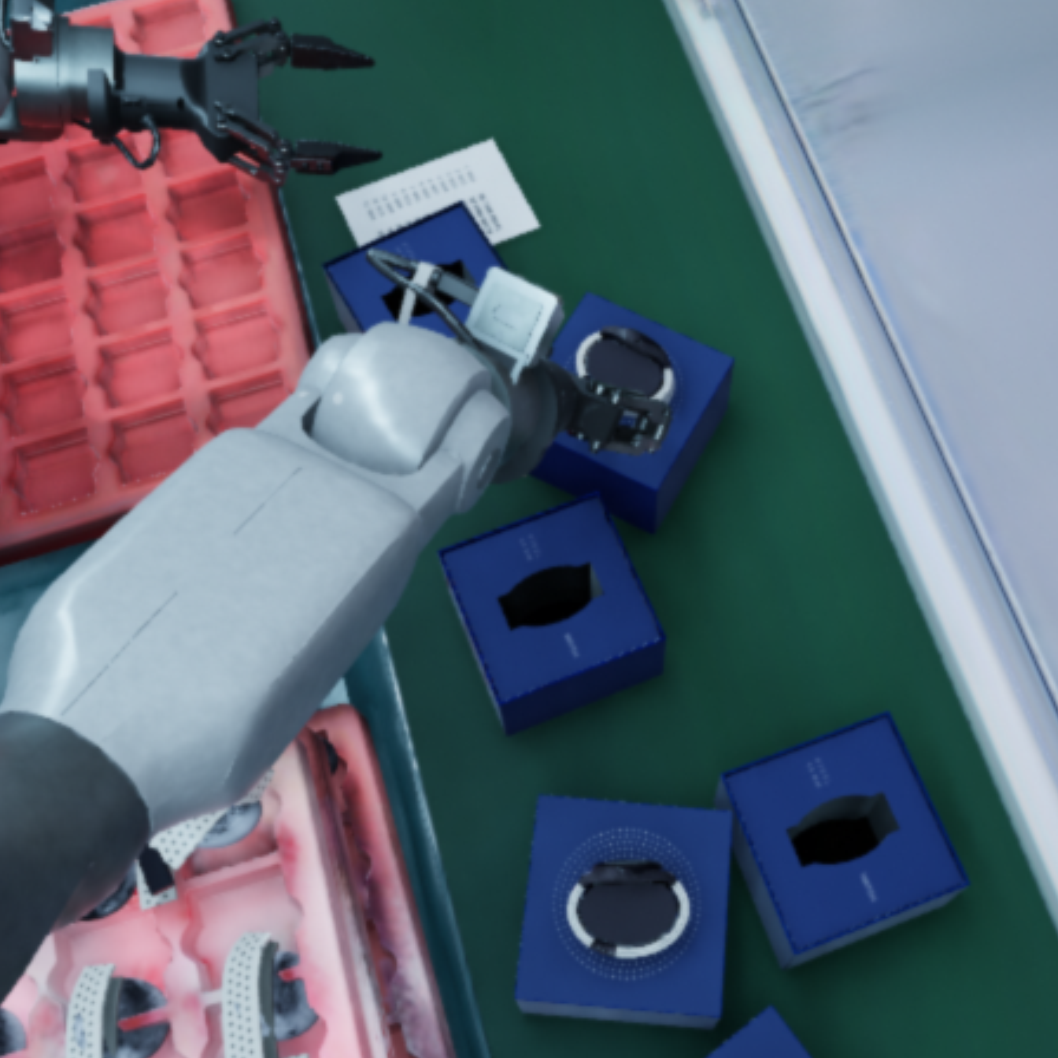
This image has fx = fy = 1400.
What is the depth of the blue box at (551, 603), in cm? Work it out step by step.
Actual size ~ 14.0 cm
Opposite edges: (518, 519), (592, 703)
Size in the image = sqrt((592 - 518)**2 + (703 - 519)**2) = 198 px
Depth = focal length * actual size / size in the image = 1400 * 14.0 / 198 = 99.0 cm
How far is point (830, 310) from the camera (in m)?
1.143
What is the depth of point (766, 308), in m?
1.152
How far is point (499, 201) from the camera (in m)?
1.189
